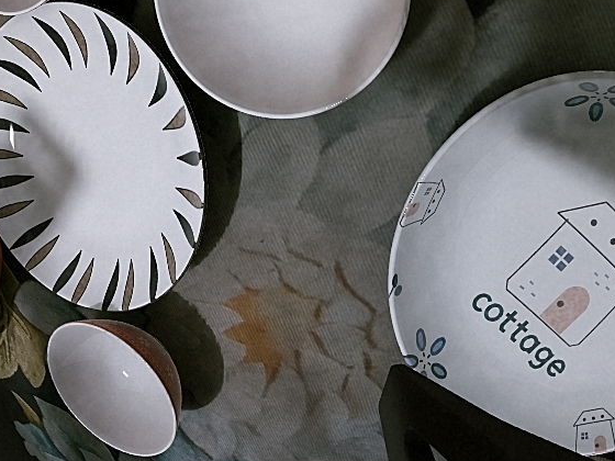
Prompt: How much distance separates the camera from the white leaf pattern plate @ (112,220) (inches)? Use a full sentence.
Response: The scene depth at the white leaf pattern plate @ (112,220) is 12.4 inches.

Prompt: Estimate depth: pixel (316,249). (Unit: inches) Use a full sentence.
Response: In this image, the depth of pixel (316,249) is roughly 11.1 inches.

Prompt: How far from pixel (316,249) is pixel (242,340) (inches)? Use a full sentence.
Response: Measured in 3D, the distance from pixel (242,340) to pixel (316,249) is 3.4 inches.

